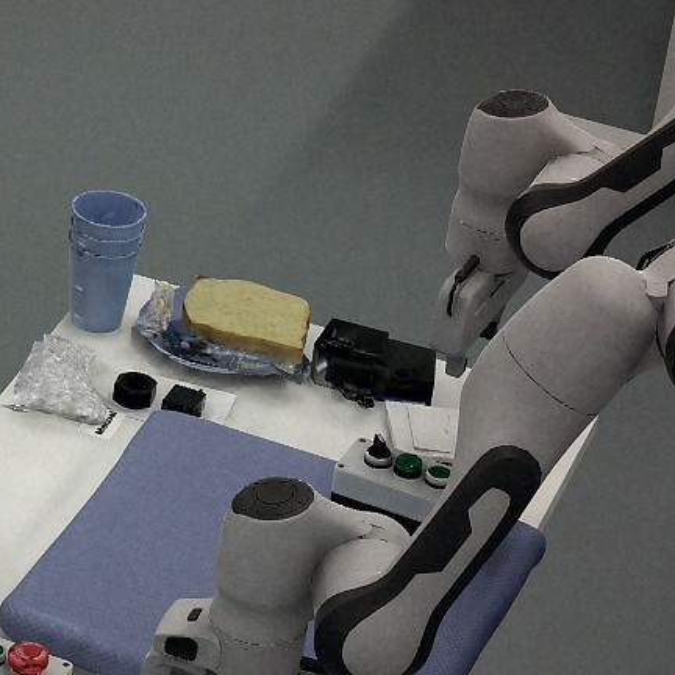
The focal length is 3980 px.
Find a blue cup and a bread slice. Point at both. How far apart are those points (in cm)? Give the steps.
Blue cup: at (116, 217), depth: about 446.9 cm
Bread slice: at (241, 310), depth: about 443.0 cm
Difference across the image: about 17.4 cm
Depth difference = 446.9 - 443.0 = 3.9 cm
Total distance = sqrt(difference across the image^2 + depth difference^2) = sqrt(17.4^2 + 3.9^2) = 17.8 cm
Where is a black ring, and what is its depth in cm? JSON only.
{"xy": [127, 389], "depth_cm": 432.8}
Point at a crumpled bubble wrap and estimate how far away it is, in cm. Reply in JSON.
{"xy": [61, 374], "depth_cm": 432.5}
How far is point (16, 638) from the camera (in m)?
3.925
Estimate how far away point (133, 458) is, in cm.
417.7
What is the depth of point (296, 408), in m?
4.383
